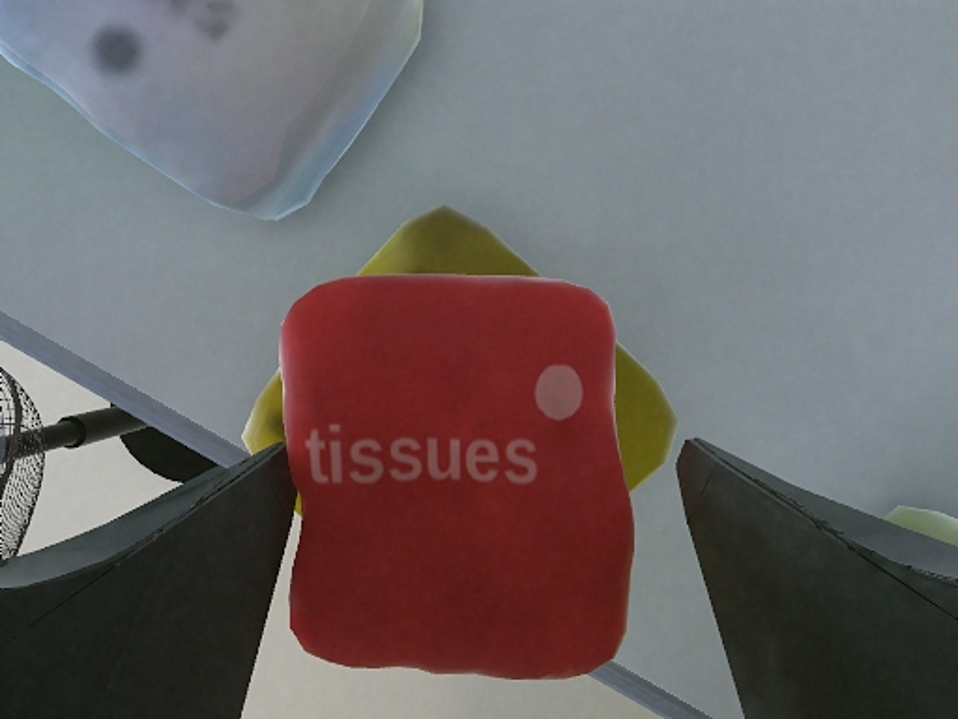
pixel (113, 128) sideways distance from gripper (inches; use signs: + is right)	-4.2
fingertips to pixel (629, 366) (inches)	2.5
pixel (90, 47) side relative to gripper (left/right)	left
pixel (90, 47) approach-axis distance ahead of gripper (inches)	4.0
